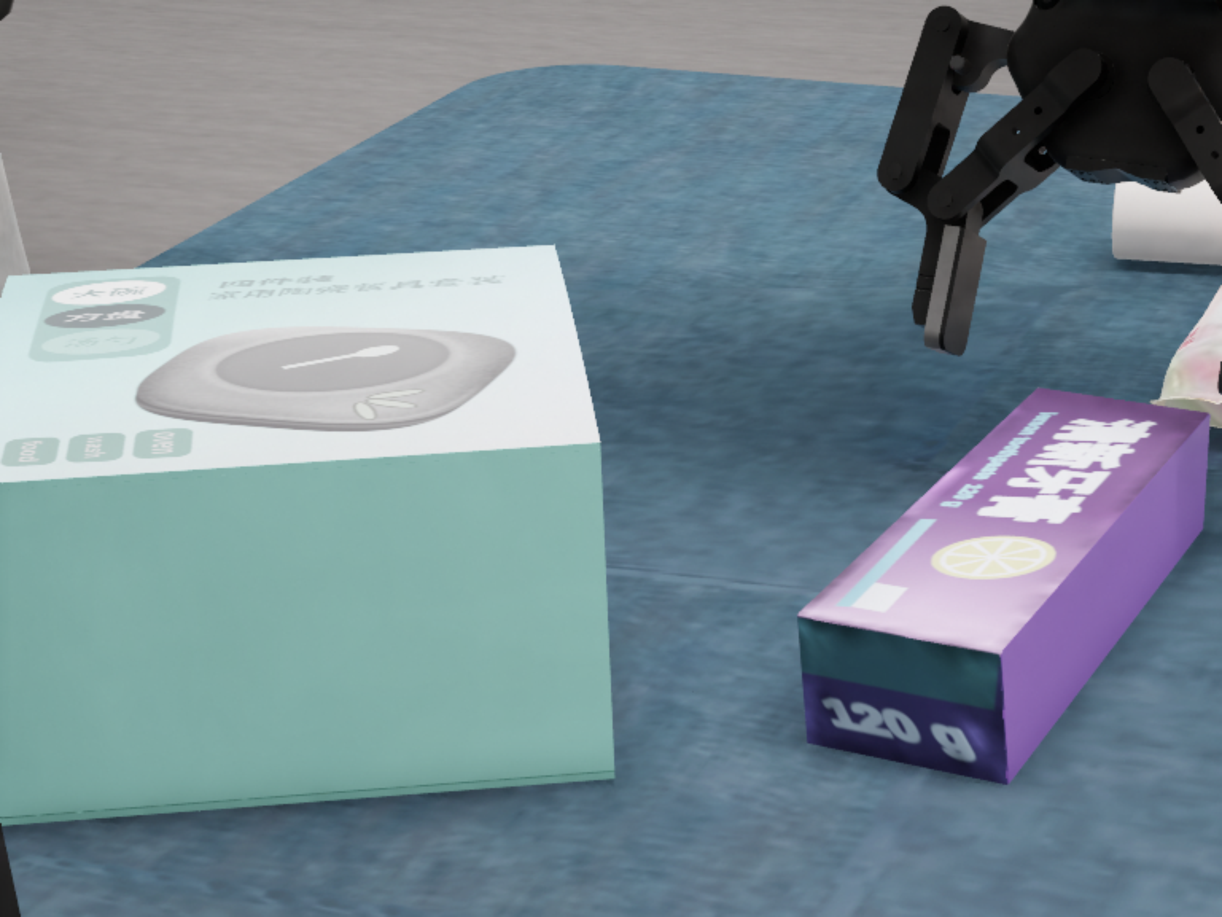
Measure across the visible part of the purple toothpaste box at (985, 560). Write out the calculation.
True span ≈ 6.8 cm
Endpoints: (913, 505), (1107, 653)
Span in pixels = √((1107 - 913)² + (653 - 505)²) = 244 px
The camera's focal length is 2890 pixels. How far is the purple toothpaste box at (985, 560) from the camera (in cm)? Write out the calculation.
Depth = focal length × true span / span in pixels = 2890 × 6.8 / 244 = 80.5 cm
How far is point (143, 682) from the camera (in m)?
0.73
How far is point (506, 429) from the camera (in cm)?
73.3
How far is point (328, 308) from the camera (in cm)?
82.0
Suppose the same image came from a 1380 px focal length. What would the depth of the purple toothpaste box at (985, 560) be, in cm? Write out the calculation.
Depth = focal length × true span / span in pixels = 1380 × 6.8 / 244 = 38.5 cm
